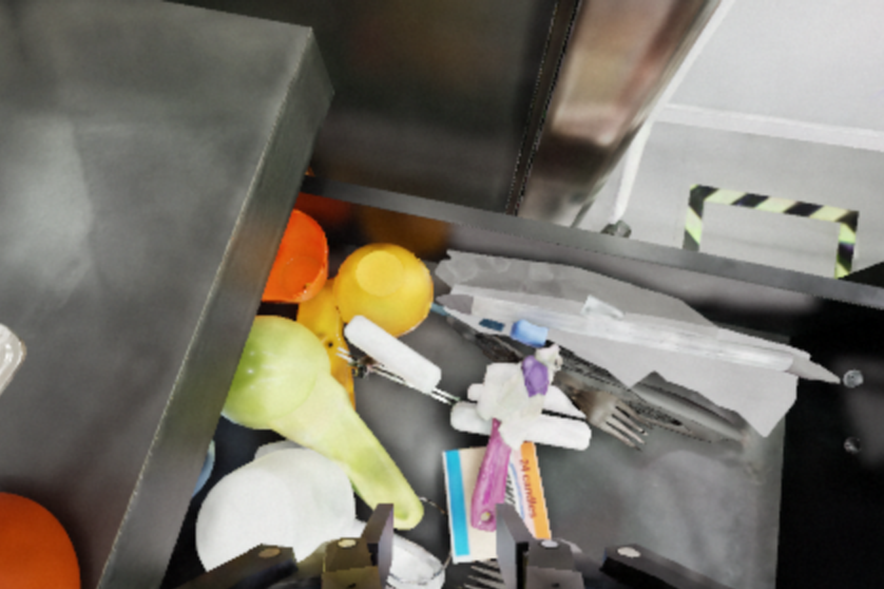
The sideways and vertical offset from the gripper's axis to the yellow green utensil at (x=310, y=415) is 3.4 inches left and 1.4 inches up.
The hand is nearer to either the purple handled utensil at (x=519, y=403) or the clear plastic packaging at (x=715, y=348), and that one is the purple handled utensil.
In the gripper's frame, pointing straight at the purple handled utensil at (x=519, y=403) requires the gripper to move up.
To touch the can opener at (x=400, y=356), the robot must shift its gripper 1.1 inches left, 2.9 inches up and 3.8 inches forward.
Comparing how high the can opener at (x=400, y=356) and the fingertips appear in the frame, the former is higher.
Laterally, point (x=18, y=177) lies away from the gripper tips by 8.1 inches left.
